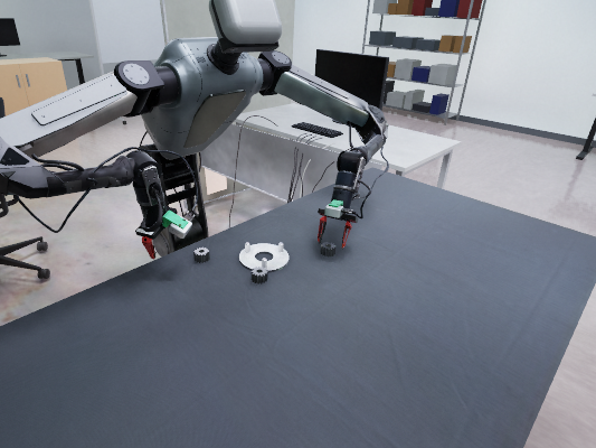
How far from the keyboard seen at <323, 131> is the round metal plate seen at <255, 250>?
69.5 inches.

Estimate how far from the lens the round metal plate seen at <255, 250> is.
45.1 inches.

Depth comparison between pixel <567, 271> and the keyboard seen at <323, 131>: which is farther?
The keyboard seen at <323, 131>.

